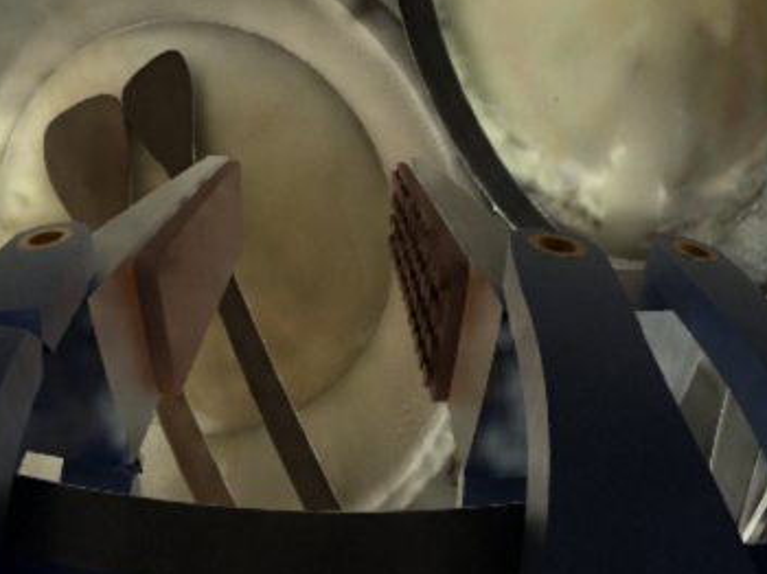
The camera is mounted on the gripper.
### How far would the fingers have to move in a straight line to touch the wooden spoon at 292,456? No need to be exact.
~11 cm

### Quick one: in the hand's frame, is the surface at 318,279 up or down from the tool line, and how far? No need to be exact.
7 cm down

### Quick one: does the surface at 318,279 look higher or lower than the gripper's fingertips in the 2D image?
lower

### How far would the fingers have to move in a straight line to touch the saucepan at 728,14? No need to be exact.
~20 cm

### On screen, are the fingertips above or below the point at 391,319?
above

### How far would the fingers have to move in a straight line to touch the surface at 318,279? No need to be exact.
~13 cm

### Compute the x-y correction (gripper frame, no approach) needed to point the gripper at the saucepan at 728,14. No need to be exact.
17 cm to the right, 7 cm up

